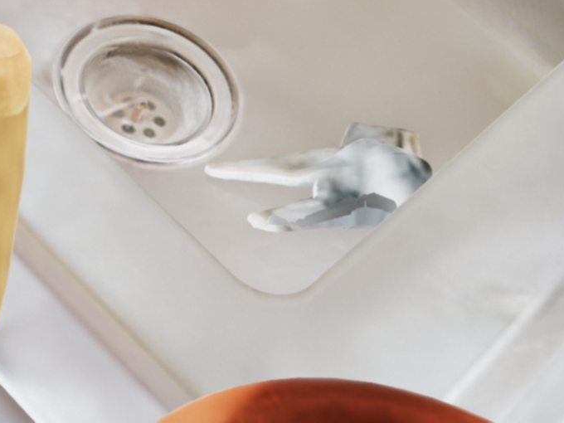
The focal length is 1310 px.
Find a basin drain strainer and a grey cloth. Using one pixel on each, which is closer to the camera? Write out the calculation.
Basin drain strainer: at (167, 89), depth: about 84.1 cm
Grey cloth: at (352, 184), depth: about 74.2 cm
Compare the depths: 74.2 < 84.1
Closer to the camera: grey cloth
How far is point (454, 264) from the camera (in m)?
0.443
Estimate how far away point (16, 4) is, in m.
0.809
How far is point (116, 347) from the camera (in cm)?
37.8
